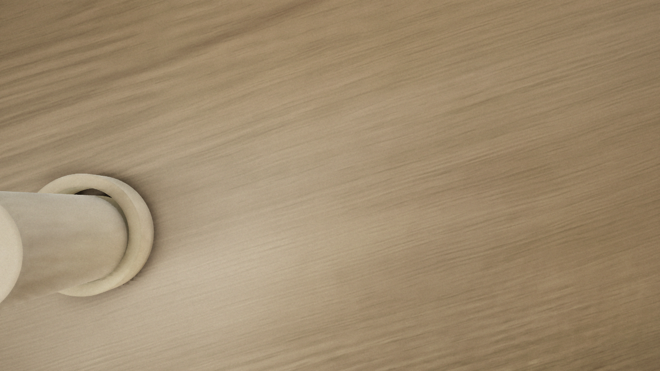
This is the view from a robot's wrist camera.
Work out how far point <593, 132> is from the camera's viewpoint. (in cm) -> 24.4 cm.
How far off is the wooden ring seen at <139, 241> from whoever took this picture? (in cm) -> 22.7 cm.
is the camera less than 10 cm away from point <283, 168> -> No.
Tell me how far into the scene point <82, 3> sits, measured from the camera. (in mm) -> 247 mm.
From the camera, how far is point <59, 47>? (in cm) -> 24.6 cm.
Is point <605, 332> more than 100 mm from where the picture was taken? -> Yes.
